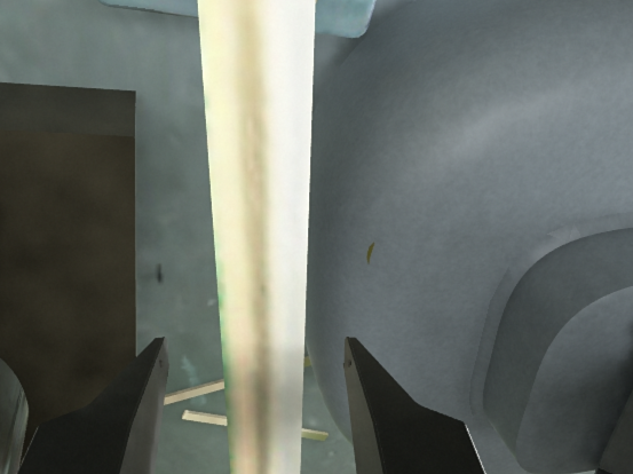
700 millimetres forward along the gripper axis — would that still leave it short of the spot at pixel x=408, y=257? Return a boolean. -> False
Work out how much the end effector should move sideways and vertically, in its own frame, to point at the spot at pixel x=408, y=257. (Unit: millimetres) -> 114 millimetres right, then 151 millimetres down.
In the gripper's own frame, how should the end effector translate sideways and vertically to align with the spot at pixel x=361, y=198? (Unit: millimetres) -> 75 millimetres right, then 107 millimetres down.
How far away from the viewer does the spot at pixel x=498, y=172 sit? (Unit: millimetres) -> 476 millimetres.
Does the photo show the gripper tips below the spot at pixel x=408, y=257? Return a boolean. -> True.
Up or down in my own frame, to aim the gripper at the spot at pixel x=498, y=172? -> Down.
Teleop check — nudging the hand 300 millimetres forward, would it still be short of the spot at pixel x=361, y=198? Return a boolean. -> True
